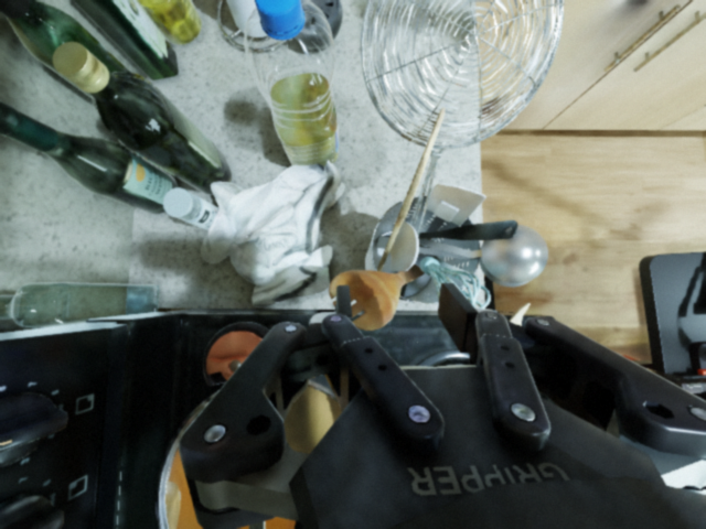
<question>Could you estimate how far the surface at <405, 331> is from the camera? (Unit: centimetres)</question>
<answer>44.1</answer>
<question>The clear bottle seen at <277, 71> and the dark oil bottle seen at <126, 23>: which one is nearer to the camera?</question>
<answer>clear bottle</answer>
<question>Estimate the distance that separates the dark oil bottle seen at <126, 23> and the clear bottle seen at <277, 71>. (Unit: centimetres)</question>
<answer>33.6</answer>
